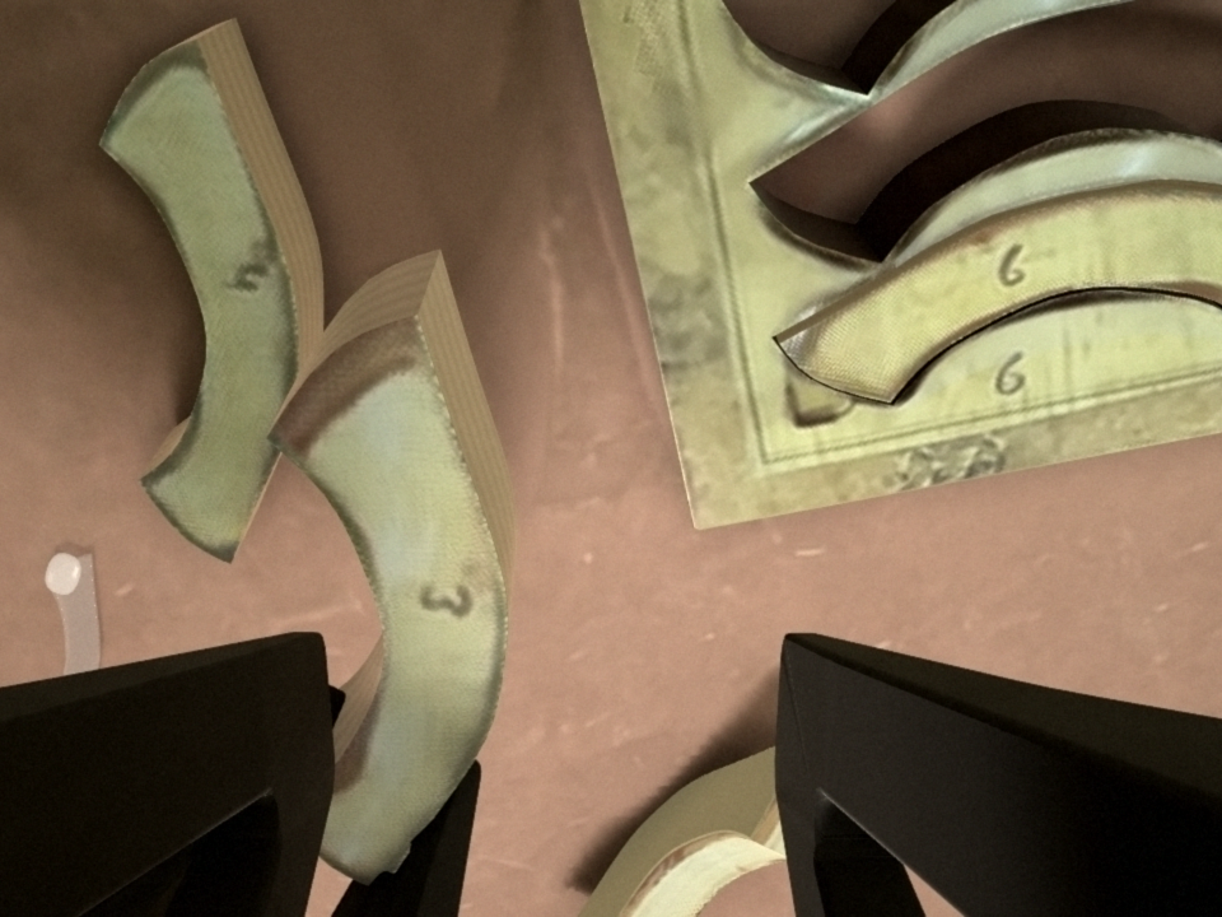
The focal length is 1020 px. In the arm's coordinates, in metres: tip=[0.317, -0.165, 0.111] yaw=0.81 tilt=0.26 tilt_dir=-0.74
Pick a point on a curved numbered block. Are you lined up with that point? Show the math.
Curved numbered block: at (424, 543)
Going straight down, the gripper lands at: (571, 228)
Error right in the image ≈ -0.017 m
Error up in the image ≈ -0.011 m
Image right, in the arm's axes = (cos(yaw), sin(yaw)) = (cos(0.81), sin(0.81)) = (0.689, 0.724)
Image up, in the arm's axes = (-sin(yaw), cos(yaw)) = (-0.724, 0.689)
Move = error right × image right + error up × image up = -0.017 × (0.689, 0.724) + (-0.011) × (-0.724, 0.689) = (-0.004, -0.020) m
Goal = tip + move = (0.317, -0.165) + (-0.004, -0.020) = (0.313, -0.185) m
Distance to move = √((-0.004)² + (-0.020)²) = 0.02040 m
Lined up (within 0.02 m)? 0.02040 ≥ 0.02, so no
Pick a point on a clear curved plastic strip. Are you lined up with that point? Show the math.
Clear curved plastic strip: at (74, 603)
Going straight down, the gripper lands at: (571, 228)
Error right in the image ≈ -0.112 m
Error up in the image ≈ -0.086 m
Image right, in the arm's axes = (cos(yaw), sin(yaw)) = (cos(0.81), sin(0.81)) = (0.689, 0.724)
Image up, in the arm's axes = (-sin(yaw), cos(yaw)) = (-0.724, 0.689)
Move = error right × image right + error up × image up = -0.112 × (0.689, 0.724) + (-0.086) × (-0.724, 0.689) = (-0.015, -0.140) m
Goal = tip + move = (0.317, -0.165) + (-0.015, -0.140) = (0.302, -0.305) m
Distance to move = √((-0.015)² + (-0.140)²) = 0.141 m
Lined up (within 0.02 m)? 0.141 ≥ 0.02, so no
